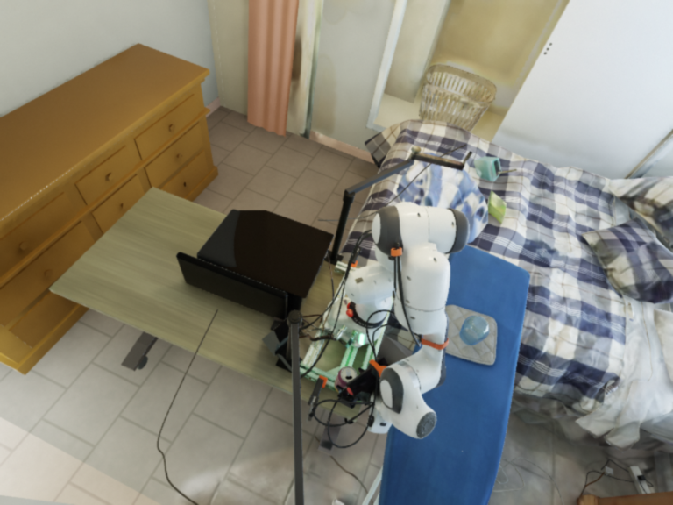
closer to camera: the green box at [497, 210] or the surface at [191, 138]? The green box at [497, 210].
Which is further into the scene, the teal cup at [485, 169] or the computer at [278, 268]? The teal cup.
I want to know how far the clear glass cup at [474, 330] is from the camera. In feet, please. Round it. Spell it out. Four feet.
When you look at this picture and think about how far things are from the camera, which would you say is nearer, the plaid pillow at [644, 272] or the surface at [92, 284]? The surface at [92, 284].
What's the camera depth reading for the surface at [67, 474] (feet)? Round it. Spell it out. Six feet.
Depth reading at the surface at [276, 379] (feet)? Round it. Spell it out. Four feet.
